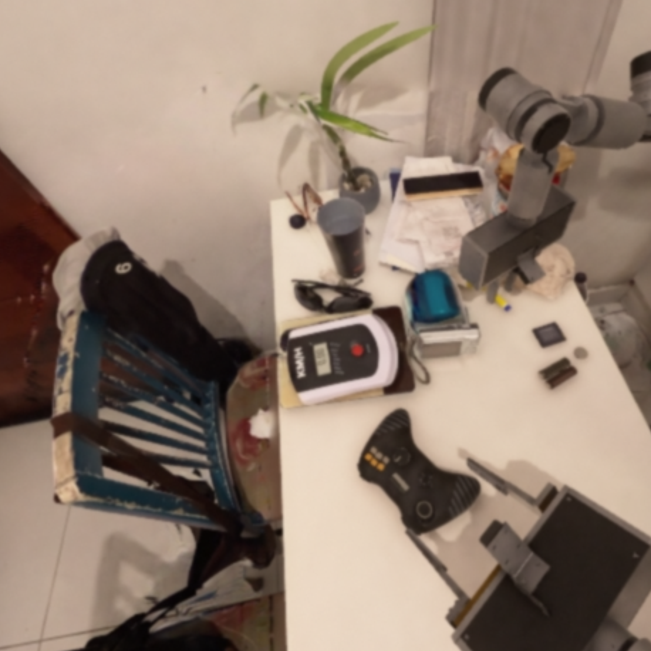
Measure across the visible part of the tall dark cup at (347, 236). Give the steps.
Actual size ≈ 6.7 cm
Edge pixels: (327, 245), (365, 230)
Apparent size = √((365 − 327)² + (245 − 230)²) = 41 px
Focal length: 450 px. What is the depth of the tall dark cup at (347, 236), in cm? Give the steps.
Distance = focal length × actual size ÷ apparent size = 450 × 6.7 ÷ 41 = 73.5 cm
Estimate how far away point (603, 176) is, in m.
1.080
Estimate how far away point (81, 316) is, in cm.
64.1
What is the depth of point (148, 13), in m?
0.644
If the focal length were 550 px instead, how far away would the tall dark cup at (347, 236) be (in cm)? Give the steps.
Distance = focal length × actual size ÷ apparent size = 550 × 6.7 ÷ 41 = 89.9 cm
